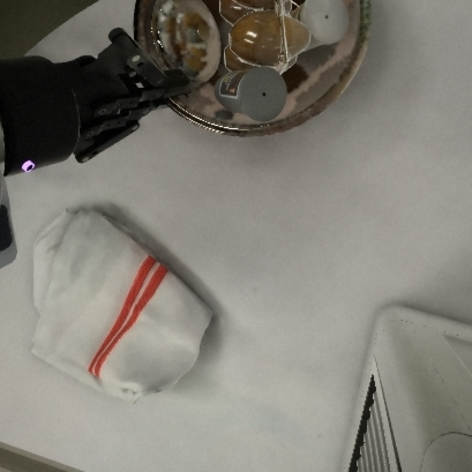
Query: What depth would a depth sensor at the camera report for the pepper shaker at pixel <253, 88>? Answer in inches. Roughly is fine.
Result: 16 inches
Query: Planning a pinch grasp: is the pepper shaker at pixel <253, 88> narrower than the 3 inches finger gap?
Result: Yep
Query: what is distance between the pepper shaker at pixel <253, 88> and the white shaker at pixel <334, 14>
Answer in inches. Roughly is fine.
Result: 4 inches
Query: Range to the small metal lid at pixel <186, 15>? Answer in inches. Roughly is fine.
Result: 18 inches
